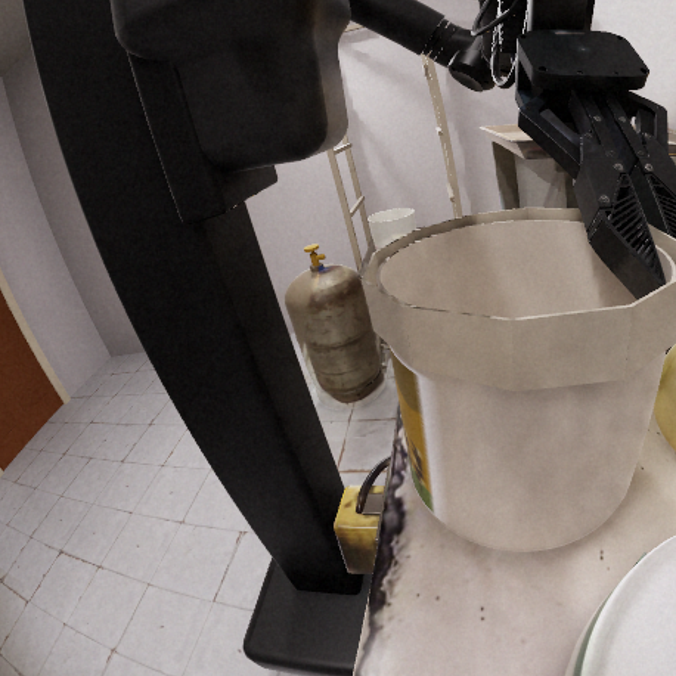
- Looking at this photo, what's the depth of pixel 524,236 in centimeters? Just the number.
= 24
- How far is the gas cylinder at pixel 352,338 to the large white bucket at pixel 560,405 in centimeters? Just the number.
= 161
- hey which is further back, the gas cylinder at pixel 352,338 or the large white bucket at pixel 560,405
= gas cylinder
- What's the extra depth of pixel 332,563 beyond pixel 574,530 in centimeters? Just the number.
= 62
